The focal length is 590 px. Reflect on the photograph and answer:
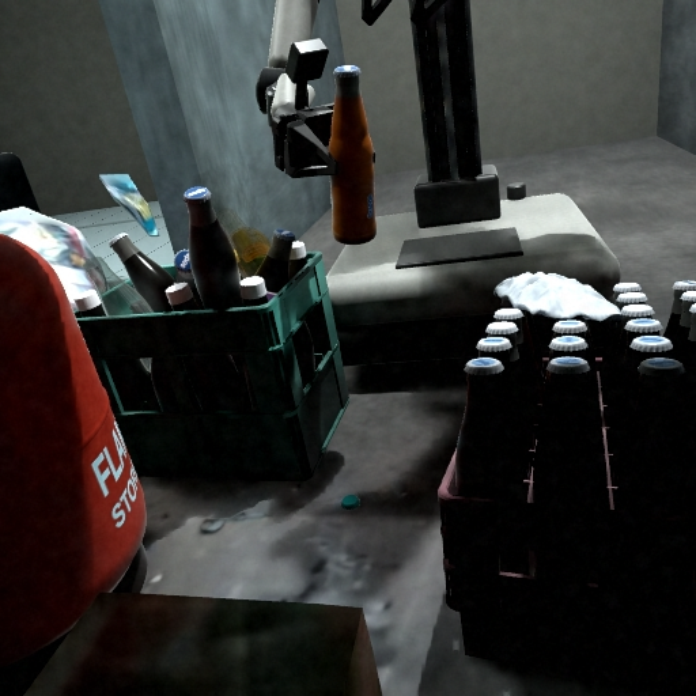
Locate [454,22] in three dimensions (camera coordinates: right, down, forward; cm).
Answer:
(18.2, -55.5, 100.2)

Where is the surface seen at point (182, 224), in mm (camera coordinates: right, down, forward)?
(-420, -313, 1496)

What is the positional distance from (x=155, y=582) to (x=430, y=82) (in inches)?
35.40

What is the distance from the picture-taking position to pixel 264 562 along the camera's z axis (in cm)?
67.6

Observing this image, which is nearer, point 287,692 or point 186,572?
point 287,692

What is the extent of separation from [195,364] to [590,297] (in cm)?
48.4

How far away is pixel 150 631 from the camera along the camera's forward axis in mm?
326

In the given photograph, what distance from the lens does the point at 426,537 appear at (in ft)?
2.190

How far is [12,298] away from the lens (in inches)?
19.37

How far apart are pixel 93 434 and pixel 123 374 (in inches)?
10.35

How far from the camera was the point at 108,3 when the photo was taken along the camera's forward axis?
51.09 inches

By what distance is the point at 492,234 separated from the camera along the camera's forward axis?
3.308 feet

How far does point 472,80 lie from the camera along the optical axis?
103.7cm

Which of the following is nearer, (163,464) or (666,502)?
(666,502)

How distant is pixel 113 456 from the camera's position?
0.606 metres

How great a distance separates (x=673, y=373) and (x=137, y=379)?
678mm

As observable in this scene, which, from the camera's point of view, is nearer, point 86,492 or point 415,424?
point 86,492
